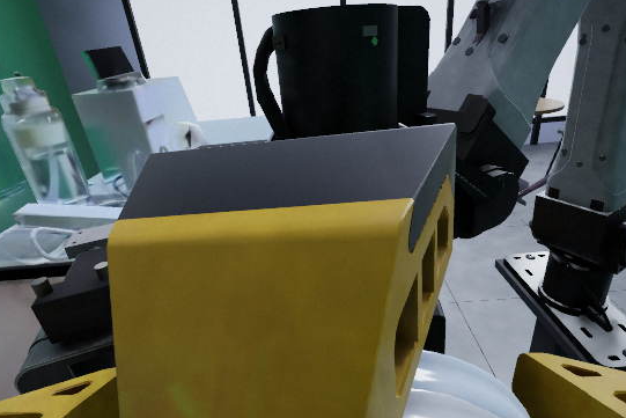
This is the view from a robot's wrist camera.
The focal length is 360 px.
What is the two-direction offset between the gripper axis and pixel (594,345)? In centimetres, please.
The alignment correction needed for pixel (594,345) in the end effector's frame is 28.0 centimetres to the right and 19.0 centimetres down.
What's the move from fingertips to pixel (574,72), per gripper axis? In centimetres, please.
Travel 22.4 centimetres to the right, 6.6 centimetres up and 26.2 centimetres forward.
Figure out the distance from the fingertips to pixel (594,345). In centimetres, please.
roughly 40.0 centimetres
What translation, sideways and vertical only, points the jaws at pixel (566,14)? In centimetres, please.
Translate 14.8 centimetres to the right and 10.0 centimetres up.
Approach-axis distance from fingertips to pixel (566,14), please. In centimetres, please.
Estimated 17.0 centimetres.
